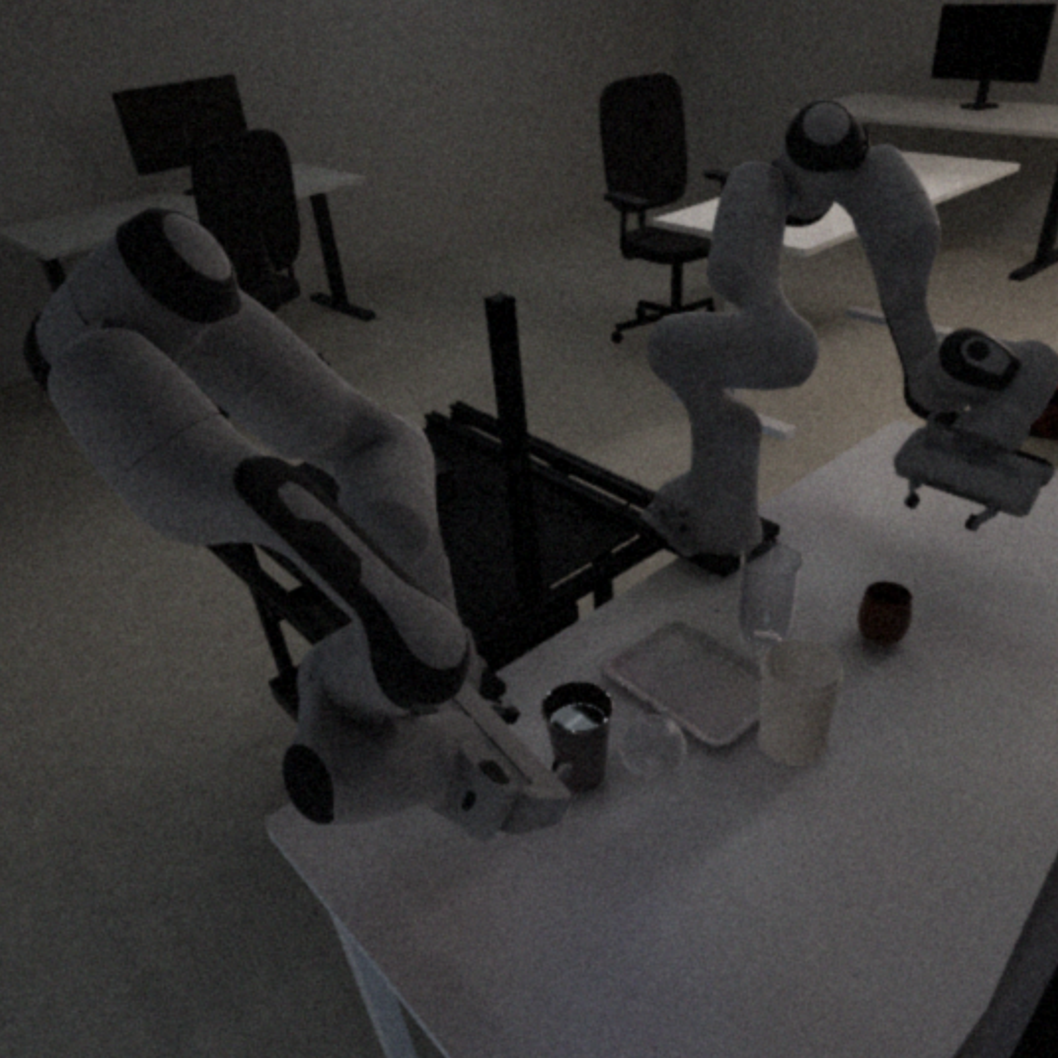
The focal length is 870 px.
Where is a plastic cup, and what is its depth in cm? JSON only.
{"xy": [790, 715], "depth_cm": 107.7}
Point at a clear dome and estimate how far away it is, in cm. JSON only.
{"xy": [648, 743], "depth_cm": 110.9}
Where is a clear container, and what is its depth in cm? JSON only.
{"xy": [774, 599], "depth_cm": 123.0}
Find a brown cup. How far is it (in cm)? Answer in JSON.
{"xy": [879, 630], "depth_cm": 127.2}
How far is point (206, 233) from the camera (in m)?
0.76
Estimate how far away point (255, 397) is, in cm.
88.5
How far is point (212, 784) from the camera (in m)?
2.17
